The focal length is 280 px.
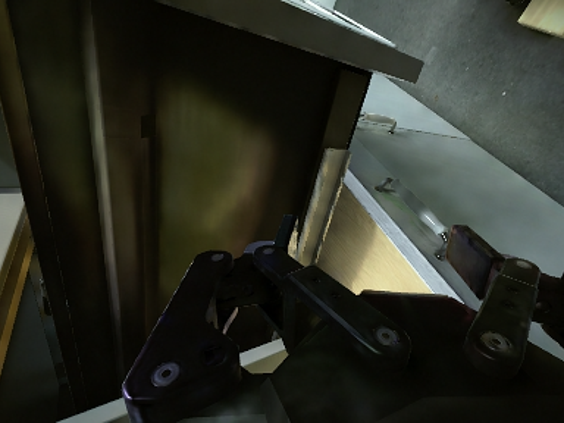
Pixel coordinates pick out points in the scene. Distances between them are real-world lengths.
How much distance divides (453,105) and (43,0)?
4.088 feet

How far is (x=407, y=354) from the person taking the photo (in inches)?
2.38

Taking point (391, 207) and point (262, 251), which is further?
point (391, 207)

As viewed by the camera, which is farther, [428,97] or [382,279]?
[428,97]

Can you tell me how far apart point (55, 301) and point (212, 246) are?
10.6 centimetres

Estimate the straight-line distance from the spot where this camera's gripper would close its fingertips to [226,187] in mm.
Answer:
116

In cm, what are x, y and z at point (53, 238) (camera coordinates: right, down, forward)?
(-13.7, 1.6, 18.7)

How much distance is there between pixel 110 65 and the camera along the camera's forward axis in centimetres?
14.9

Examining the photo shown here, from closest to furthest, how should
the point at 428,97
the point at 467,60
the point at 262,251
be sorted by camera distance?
1. the point at 262,251
2. the point at 467,60
3. the point at 428,97

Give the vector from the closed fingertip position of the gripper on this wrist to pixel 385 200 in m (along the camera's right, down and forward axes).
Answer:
(0.102, -0.025, 0.234)

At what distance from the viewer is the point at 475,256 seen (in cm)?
11.9

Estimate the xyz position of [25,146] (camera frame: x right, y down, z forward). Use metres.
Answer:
(-0.128, -0.033, 0.158)

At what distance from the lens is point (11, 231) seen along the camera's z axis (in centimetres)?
39.6

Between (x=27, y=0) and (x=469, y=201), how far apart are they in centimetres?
60.2

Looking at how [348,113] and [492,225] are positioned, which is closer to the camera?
[348,113]

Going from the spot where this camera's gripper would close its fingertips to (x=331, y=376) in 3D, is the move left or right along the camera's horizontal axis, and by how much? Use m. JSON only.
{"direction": "left", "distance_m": 0.041}

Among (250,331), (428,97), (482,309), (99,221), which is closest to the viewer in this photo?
(482,309)

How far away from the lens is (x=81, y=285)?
213 millimetres

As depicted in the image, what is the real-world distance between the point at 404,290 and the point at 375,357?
0.253 meters

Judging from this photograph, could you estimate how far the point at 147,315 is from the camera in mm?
245

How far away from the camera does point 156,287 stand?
243 millimetres

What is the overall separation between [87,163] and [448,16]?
1.374m

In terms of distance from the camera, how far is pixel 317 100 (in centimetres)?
21.9

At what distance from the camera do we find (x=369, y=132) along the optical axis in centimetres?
59.6

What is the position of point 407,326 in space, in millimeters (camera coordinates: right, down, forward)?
(36, 33, 75)

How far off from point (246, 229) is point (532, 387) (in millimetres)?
218

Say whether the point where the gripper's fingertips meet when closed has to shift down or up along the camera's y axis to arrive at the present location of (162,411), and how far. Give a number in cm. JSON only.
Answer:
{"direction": "down", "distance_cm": 3.1}
